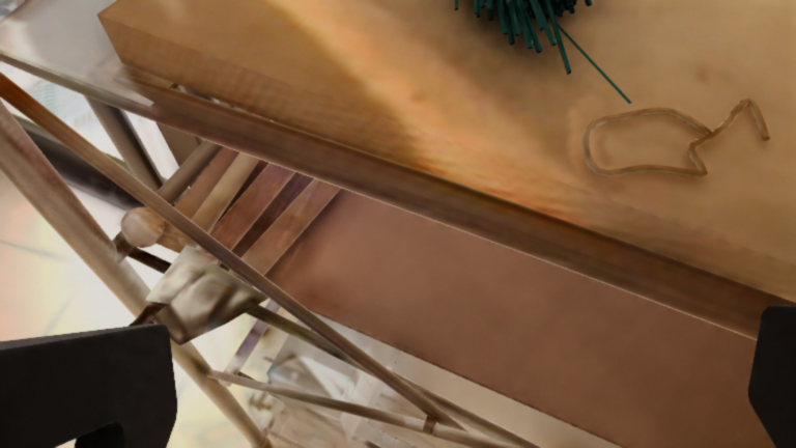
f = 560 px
Does the round brown knob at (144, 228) lie closer than 20 cm to the tips of the claw? Return a boolean.
false

Does the end effector need a leftward or rightward shift to align with the thin brown strand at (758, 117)?
right

Which is more near to the fingers, the surface at (189, 129) or the surface at (394, 313)?
the surface at (189, 129)

In the approach direction, what's the distance between the fingertips and the thin brown strand?
6.8 cm

Does the surface at (300, 227) sit on the left-hand side of the gripper in this picture? Return a boolean.
true

Camera distance of the surface at (300, 227)?
44.7 cm

